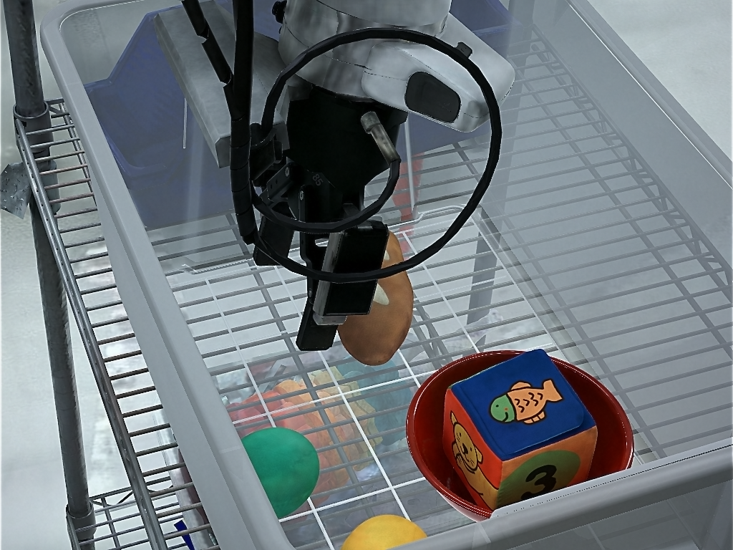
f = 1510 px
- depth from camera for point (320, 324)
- 881 millimetres
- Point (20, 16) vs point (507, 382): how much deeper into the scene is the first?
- 268 millimetres
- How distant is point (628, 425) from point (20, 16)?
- 636 millimetres
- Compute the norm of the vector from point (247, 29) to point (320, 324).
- 244 millimetres
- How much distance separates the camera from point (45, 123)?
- 1391 millimetres
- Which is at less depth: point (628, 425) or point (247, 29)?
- point (247, 29)
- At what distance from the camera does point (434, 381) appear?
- 1091 millimetres
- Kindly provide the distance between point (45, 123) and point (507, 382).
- 569 millimetres
